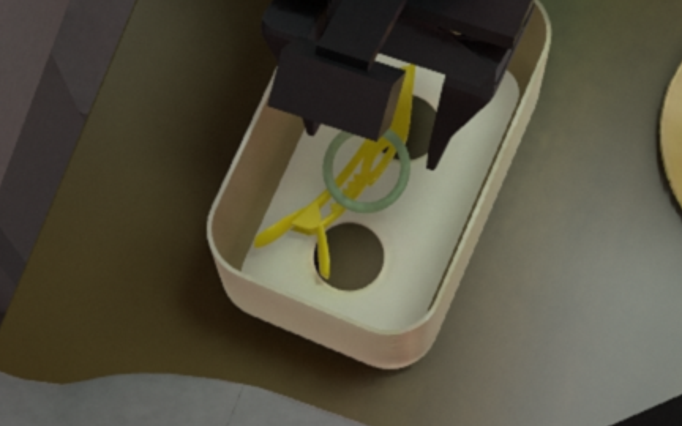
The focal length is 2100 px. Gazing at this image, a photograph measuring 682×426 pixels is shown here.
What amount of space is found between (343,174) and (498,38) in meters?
0.199

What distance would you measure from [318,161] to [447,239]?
72 mm

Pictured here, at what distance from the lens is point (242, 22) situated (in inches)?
39.94

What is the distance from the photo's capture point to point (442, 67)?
81.2 cm

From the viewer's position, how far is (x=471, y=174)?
0.991 metres

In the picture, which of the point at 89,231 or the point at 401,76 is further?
the point at 89,231

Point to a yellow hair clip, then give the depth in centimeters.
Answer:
[308,220], 96.9 centimeters

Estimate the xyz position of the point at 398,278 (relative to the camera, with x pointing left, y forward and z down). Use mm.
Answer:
(-27, 978, 31)

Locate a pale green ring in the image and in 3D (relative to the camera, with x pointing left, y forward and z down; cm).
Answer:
(346, 202), at (-0.3, 96.6, -0.5)

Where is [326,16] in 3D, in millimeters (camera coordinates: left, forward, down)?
(6, 843, -79)

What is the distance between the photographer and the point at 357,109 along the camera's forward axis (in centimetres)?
74.8

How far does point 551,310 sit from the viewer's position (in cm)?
97.5

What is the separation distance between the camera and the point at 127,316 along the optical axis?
0.978m

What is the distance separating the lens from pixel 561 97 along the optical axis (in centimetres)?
100.1

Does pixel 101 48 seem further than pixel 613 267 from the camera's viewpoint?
Yes

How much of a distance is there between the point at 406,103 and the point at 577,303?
0.123 metres

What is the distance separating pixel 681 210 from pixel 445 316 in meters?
0.122

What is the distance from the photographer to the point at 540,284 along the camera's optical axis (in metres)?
0.978

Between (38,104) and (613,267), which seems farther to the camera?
(38,104)
